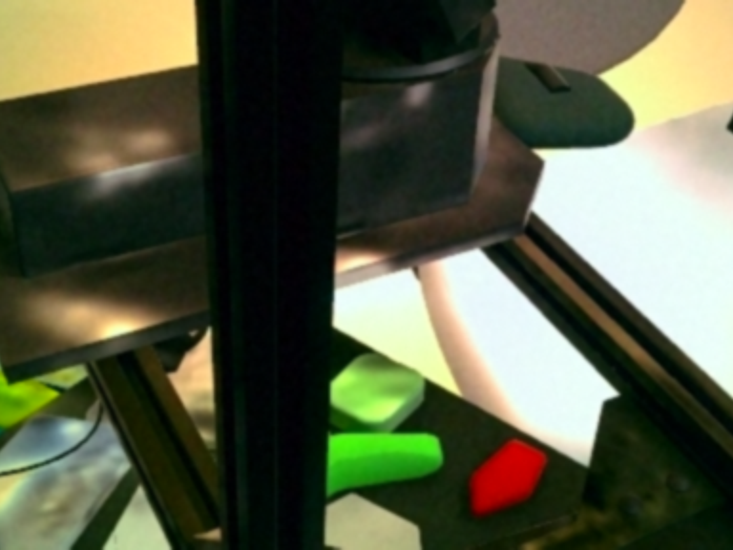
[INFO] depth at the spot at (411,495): 22.9 inches
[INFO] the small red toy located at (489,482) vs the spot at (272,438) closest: The spot at (272,438)
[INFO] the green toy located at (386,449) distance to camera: 22.7 inches
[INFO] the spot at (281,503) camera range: 10.6 inches
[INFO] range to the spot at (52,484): 21.9 inches
